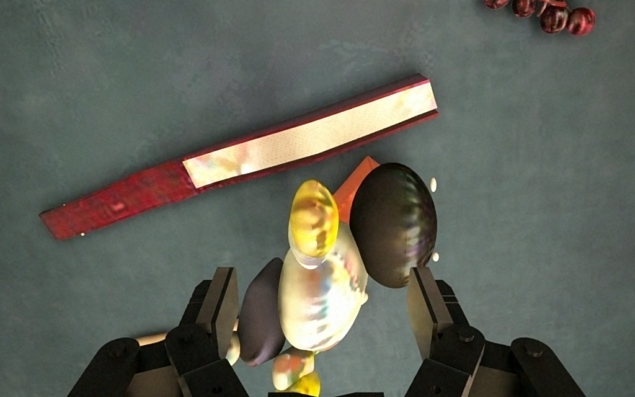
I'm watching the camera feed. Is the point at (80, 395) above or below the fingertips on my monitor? below
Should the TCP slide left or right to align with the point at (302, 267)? left
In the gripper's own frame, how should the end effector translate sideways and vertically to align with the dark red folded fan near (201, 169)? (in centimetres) 9.2 cm left / 1.0 cm down
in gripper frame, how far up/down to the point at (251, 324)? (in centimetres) 5.0 cm down
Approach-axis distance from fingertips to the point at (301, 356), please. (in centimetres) 5.3 cm
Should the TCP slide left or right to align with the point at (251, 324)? left
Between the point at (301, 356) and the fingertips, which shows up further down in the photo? the point at (301, 356)
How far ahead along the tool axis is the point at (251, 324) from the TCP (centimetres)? 3.8 cm
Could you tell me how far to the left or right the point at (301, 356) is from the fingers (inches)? 0.5 in left
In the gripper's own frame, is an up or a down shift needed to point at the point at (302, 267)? down
